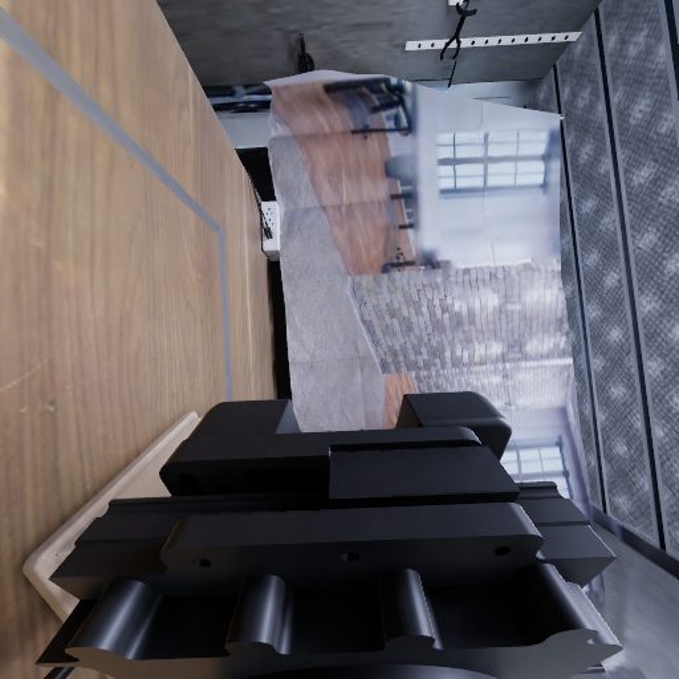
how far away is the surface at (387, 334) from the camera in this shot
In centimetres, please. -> 59 centimetres
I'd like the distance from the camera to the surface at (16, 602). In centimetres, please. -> 12 centimetres
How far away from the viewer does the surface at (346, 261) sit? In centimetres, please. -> 59 centimetres
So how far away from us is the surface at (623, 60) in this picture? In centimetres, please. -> 94 centimetres
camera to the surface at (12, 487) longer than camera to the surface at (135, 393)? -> No
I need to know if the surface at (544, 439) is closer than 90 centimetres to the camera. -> Yes
